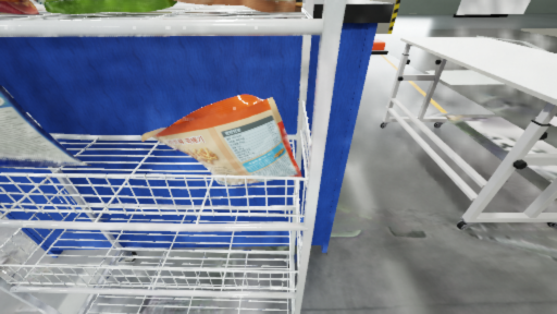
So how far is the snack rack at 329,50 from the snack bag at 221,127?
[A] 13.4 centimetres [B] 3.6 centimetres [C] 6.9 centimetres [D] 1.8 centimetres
[A] 13.4 centimetres
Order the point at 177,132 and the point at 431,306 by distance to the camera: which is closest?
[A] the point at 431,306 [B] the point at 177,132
[B] the point at 177,132
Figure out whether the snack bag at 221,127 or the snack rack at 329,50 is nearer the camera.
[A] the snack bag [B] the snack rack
[B] the snack rack
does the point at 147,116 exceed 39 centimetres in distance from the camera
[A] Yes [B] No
[A] Yes
